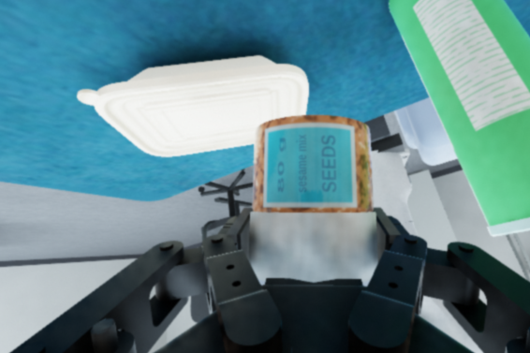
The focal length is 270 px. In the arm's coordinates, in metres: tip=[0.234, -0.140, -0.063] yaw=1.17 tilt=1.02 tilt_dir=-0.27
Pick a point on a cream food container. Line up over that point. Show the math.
Cream food container: pixel (258, 93)
Spot straight below the gripper: (309, 214)
Error right in the image ≈ -0.022 m
Error up in the image ≈ -0.048 m (as if seen from straight overhead; perspective puts the point's pixel above the landing spot)
Image right, in the arm's axes = (cos(yaw), sin(yaw)) = (cos(1.17), sin(1.17)) = (0.390, 0.921)
Image up, in the arm's axes = (-sin(yaw), cos(yaw)) = (-0.921, 0.390)
Move = error right × image right + error up × image up = -0.022 × (0.390, 0.921) + (-0.048) × (-0.921, 0.390) = (0.036, -0.039) m
Goal = tip + move = (0.234, -0.140) + (0.036, -0.039) = (0.270, -0.179) m
Length of the move = √(0.036² + (-0.039)²) = 0.053 m
Lined up before moving (within 0.02 m)? 0.053 ≥ 0.02, so no
